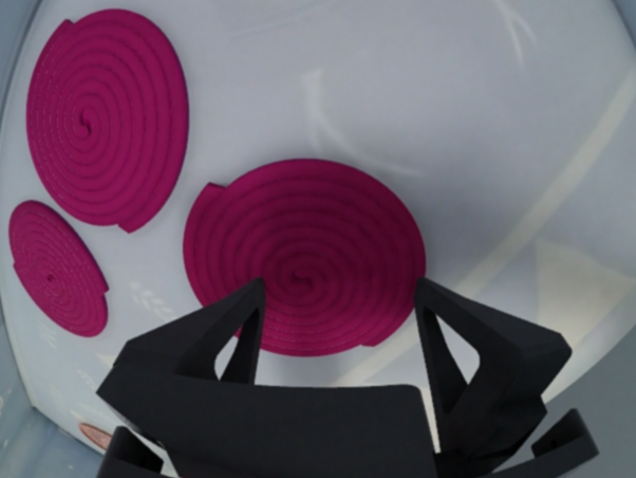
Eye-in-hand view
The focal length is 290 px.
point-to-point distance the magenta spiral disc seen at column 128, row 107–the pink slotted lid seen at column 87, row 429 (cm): 56.8
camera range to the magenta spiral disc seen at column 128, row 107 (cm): 10.5
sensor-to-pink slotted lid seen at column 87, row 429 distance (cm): 32.4
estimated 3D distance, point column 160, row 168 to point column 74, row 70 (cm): 7.9
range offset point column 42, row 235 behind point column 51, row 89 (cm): 4.2
